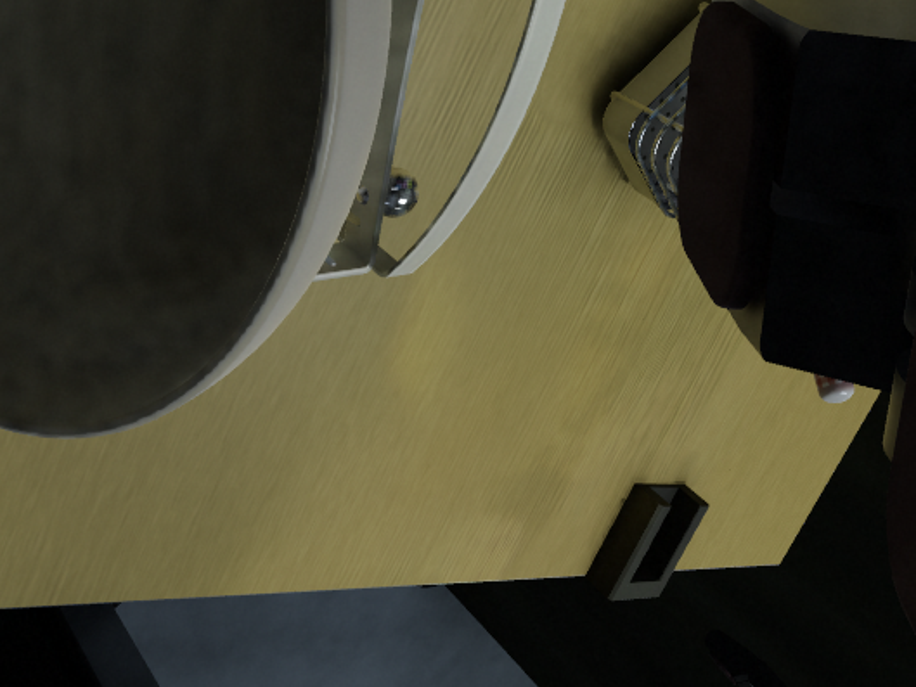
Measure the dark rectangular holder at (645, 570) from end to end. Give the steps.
True span ≈ 8.5 cm
Edges: (614, 600), (677, 484)
Apparent span = √((677 − 614)² + (600 − 484)²) = 132 px
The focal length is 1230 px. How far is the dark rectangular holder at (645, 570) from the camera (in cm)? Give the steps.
Distance = focal length × true span / apparent span = 1230 × 8.5 / 132 = 79.2 cm
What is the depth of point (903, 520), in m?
0.082
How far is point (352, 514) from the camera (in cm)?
64.2
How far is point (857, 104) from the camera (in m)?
0.110
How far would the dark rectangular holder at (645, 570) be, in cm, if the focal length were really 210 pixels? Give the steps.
Distance = focal length × true span / apparent span = 210 × 8.5 / 132 = 13.5 cm
